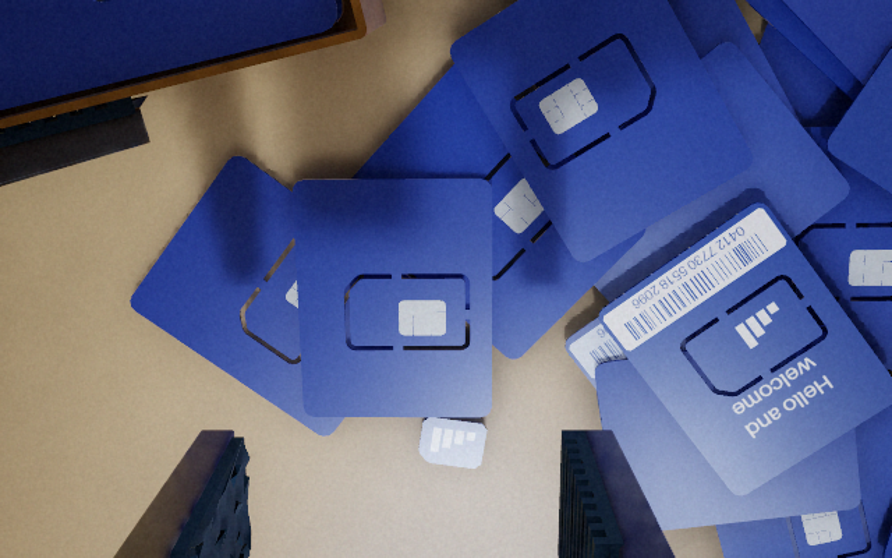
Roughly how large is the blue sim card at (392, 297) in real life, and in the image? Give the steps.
Real size: about 5.5 cm
Opposite edges: (392, 178), (392, 417)
Apparent size = 417 - 178 = 239 px
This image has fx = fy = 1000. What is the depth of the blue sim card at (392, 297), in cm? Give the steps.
Distance from the camera = focal length * real size / apparent size = 1000 * 5.5 / 239 = 23.0 cm
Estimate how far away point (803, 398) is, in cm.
22.2
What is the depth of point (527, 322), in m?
0.226
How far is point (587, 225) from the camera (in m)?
0.217
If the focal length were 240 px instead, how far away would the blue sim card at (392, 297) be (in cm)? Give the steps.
Distance from the camera = focal length * real size / apparent size = 240 * 5.5 / 239 = 5.5 cm
